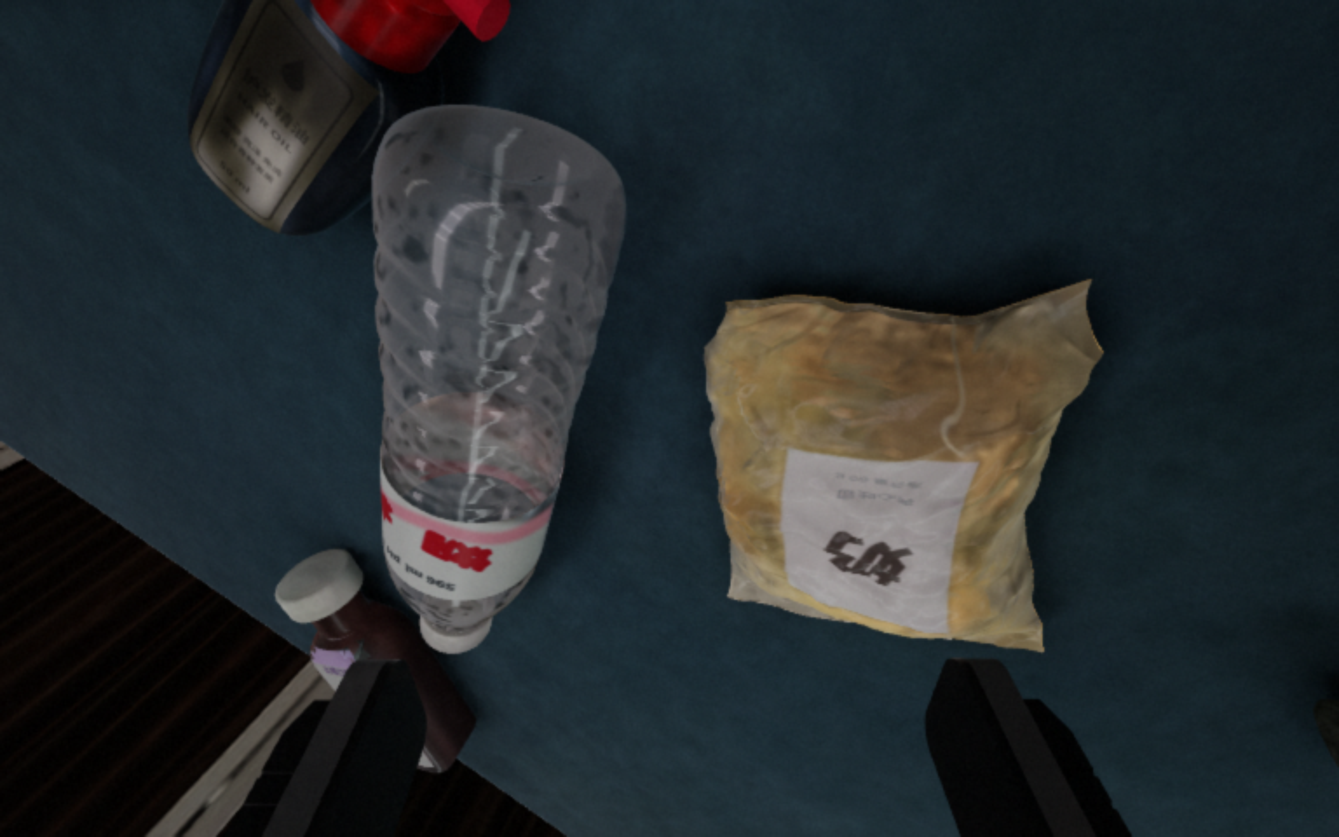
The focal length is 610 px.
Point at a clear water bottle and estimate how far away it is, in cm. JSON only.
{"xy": [485, 272], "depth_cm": 13.2}
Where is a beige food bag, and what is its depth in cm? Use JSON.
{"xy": [846, 501], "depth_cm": 15.5}
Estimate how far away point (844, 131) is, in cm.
14.6
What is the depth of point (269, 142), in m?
0.16
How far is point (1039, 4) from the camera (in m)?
0.12
